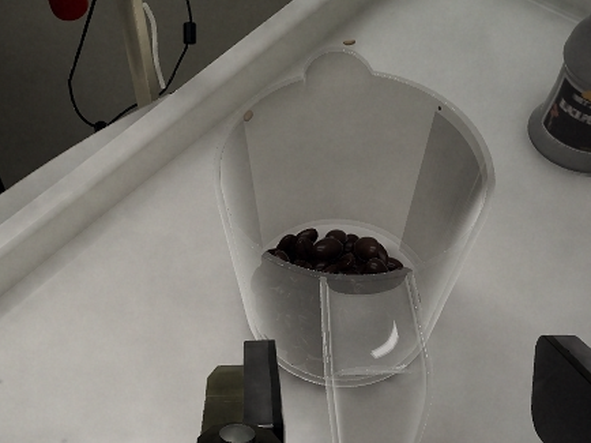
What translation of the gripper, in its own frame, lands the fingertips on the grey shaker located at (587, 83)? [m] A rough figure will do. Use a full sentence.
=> The TCP reaches the grey shaker located at (587, 83) after a tool-frame translation of 0.10 meters right, 0.05 meters up and 0.16 meters forward.
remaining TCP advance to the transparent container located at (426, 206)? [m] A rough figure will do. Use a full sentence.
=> For the fingertips to be even with the transparent container located at (426, 206), the arm must advance 0.12 meters.
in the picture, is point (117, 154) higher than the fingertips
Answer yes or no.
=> Yes.
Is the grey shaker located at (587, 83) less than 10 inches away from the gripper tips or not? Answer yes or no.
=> yes
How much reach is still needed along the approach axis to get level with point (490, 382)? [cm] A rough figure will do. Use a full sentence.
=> Moving straight along its axis, the tool tip reaches the level of point (490, 382) after 11 centimeters.
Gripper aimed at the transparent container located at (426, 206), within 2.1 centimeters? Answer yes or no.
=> no
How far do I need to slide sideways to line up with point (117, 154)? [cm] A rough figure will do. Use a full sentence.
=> To line the gripper up with point (117, 154), it needs to move 8 centimeters left.
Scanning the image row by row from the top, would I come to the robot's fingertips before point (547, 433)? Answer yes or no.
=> Yes.
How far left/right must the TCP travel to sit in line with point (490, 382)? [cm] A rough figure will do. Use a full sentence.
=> Seen from the wrist camera, point (490, 382) is offset from the fingertips by 6 centimeters right.
